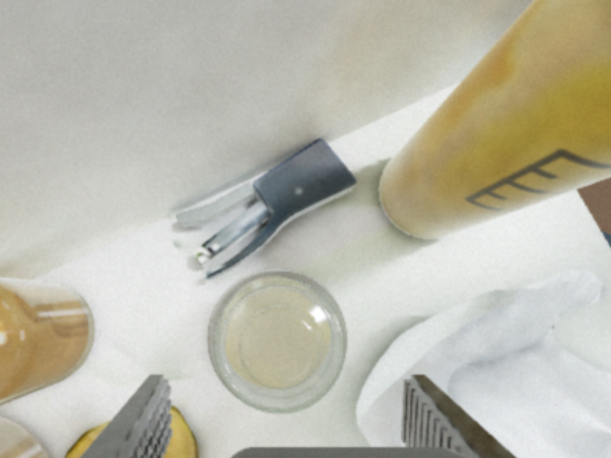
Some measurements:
which is nearer, the surface at (110, 117) or the surface at (332, 270)
Answer in a sentence.
Measured from the camera, the closer of the surface at (110, 117) and the surface at (332, 270) is the surface at (110, 117).
How distant is the surface at (138, 310) from the stapler at (298, 184) in centimetres? No need to be exact. Answer in a sentence.
The 3D distance between the stapler at (298, 184) and the surface at (138, 310) comes to 16 centimetres.
Is the separation between the stapler at (298, 184) and the camera under 67 centimetres? (Y/N)
Y
Please tell me the depth of the surface at (175, 262) as seen from the camera. (in centimetres) No need to be exact. Answer in a sentence.
The distance from the camera to the surface at (175, 262) is 30 centimetres.
Need depth of the surface at (138, 310) from the camera. (in centimetres) No need to be exact. Answer in a sentence.
The surface at (138, 310) appears at a camera distance of 29 centimetres.
the depth at the surface at (503, 199) in centimetres? No need to be exact. Answer in a sentence.
In camera coordinates, the surface at (503, 199) has a depth of 21 centimetres.
how far is it the surface at (503, 199) to the surface at (332, 270)
(in centimetres) No need to be exact. Answer in a sentence.
A straight line from the surface at (503, 199) to the surface at (332, 270) would be 14 centimetres long.
Depth to the surface at (3, 227), please. (in centimetres) No need to be exact. Answer in a sentence.
From where the picture was taken, the surface at (3, 227) is about 19 centimetres away.
